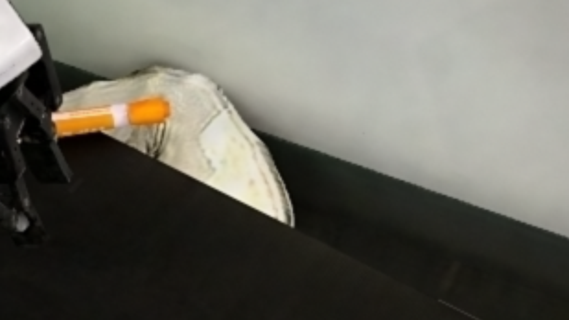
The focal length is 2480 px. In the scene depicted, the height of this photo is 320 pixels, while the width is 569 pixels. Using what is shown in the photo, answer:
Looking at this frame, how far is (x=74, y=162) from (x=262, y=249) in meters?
0.148

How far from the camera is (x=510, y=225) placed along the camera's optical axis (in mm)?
2732

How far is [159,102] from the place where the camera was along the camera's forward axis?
5.576 ft

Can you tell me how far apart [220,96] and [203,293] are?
3.815ft

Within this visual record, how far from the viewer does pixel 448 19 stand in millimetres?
2512

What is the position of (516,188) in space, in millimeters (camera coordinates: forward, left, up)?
(2683, -252, -31)

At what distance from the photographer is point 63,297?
1622 millimetres

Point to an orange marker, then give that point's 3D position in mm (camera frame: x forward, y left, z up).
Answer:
(115,113), at (1695, 115, 32)

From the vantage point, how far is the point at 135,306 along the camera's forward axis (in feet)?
5.302

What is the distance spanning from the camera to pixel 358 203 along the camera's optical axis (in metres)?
2.825

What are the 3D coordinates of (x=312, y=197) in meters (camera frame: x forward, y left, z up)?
(2.856, -0.032, -0.043)

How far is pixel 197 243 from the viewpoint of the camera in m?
1.646

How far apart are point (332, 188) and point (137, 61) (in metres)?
0.264

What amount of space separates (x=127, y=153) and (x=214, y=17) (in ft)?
3.267

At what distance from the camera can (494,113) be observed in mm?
2598
